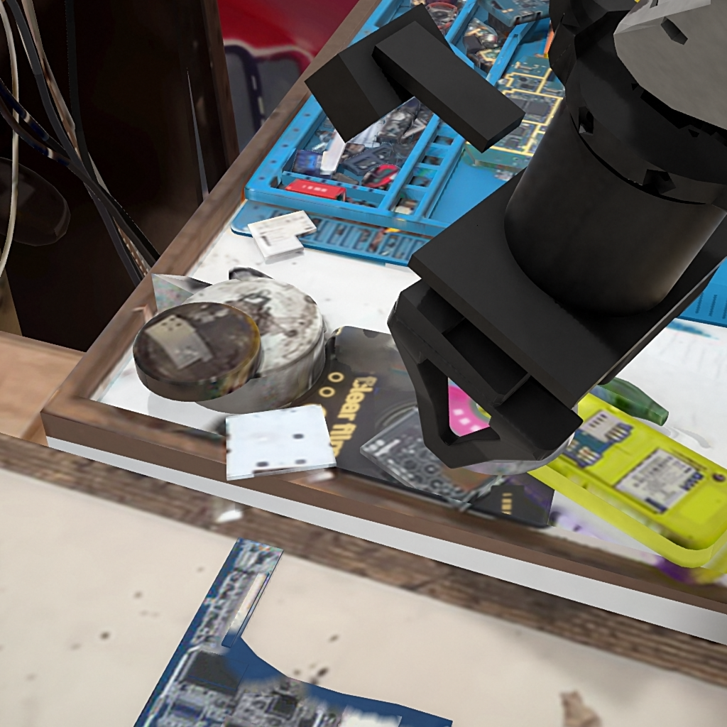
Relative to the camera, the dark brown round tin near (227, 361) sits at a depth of 53.3 centimeters.
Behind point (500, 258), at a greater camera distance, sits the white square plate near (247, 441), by 12.7 centimeters.
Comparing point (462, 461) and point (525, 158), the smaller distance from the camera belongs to point (462, 461).
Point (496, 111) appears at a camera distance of 41.1 centimeters.
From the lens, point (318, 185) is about 66.1 centimeters away.
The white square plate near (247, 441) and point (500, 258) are 16.6 centimeters apart.
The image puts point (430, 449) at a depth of 47.3 centimeters.
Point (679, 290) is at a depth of 40.9 centimeters.
